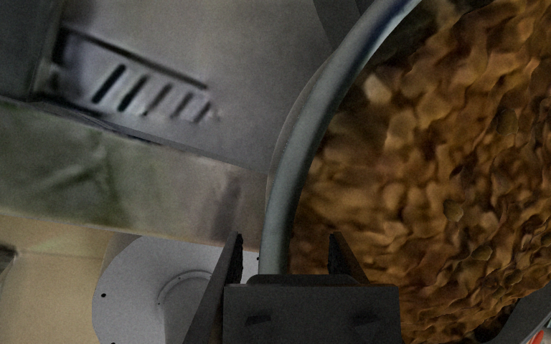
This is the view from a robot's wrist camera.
How far is the spot at x=14, y=81 from the spot at x=476, y=208? Report lengths in inches. Return JSON.
=> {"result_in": 12.6}
How far off is the spot at x=499, y=296 from whoever took this picture? Report lengths in inches. Return JSON.
=> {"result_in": 9.2}
Camera distance of the spot at x=476, y=208? Report lengths in inches. Return JSON.
=> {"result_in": 7.5}
Which is nearer in depth, the spot at x=30, y=44 or the spot at x=367, y=118? Return JSON.
=> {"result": "spot at x=367, y=118"}
From where the camera stands, is the spot at x=14, y=81 or the spot at x=490, y=283 closer? Return JSON.
=> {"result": "spot at x=14, y=81"}
I'd like the distance from the camera to the spot at x=532, y=233. Report lengths in inches. Return JSON.
=> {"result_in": 8.6}
